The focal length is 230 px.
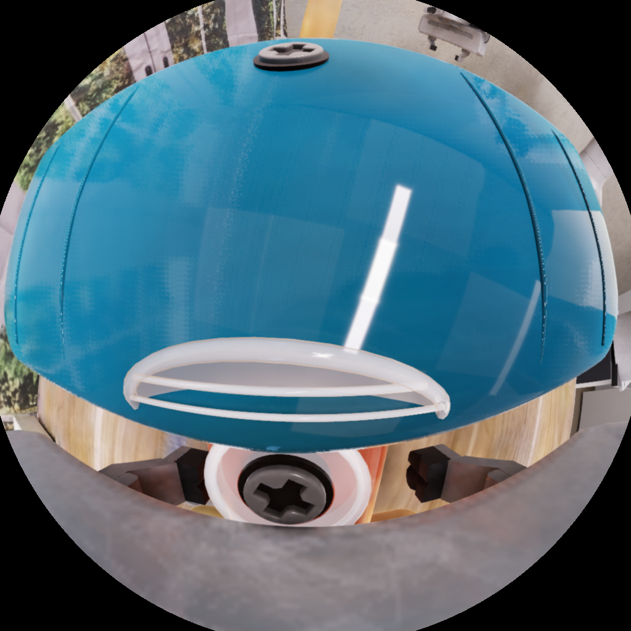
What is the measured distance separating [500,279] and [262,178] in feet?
0.13

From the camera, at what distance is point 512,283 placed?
27 mm

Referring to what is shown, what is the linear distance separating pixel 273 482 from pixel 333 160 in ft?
0.16

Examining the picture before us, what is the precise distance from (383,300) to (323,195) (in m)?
0.02

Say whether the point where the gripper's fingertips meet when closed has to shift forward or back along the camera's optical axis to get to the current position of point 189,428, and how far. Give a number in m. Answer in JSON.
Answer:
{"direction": "back", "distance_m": 0.049}

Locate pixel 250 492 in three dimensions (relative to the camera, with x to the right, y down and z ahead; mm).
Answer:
(-11, 30, 30)

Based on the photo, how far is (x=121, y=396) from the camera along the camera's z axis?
1.05 inches

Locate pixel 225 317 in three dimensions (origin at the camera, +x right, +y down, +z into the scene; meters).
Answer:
(-0.011, 0.000, 0.027)

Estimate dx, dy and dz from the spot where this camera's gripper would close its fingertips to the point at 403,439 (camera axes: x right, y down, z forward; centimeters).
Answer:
(1.4, -4.5, -4.8)

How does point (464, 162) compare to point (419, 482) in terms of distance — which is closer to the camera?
point (464, 162)

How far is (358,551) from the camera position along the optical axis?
0.069 ft

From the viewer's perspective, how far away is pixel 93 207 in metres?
0.03

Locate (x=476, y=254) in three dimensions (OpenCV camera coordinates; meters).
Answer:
(0.024, -0.009, 0.027)

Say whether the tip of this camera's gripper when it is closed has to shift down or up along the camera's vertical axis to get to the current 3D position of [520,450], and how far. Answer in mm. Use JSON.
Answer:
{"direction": "down", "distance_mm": 79}

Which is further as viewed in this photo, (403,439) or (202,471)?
(202,471)

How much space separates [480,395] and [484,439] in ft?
0.66

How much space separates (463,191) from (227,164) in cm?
3.6

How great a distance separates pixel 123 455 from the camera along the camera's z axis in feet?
0.43

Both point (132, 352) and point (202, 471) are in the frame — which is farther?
point (202, 471)

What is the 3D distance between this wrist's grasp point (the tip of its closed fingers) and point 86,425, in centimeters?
25.5

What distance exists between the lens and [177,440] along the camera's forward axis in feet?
0.46

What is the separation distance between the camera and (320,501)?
30 mm

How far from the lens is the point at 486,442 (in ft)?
0.47

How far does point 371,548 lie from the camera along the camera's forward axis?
21 mm
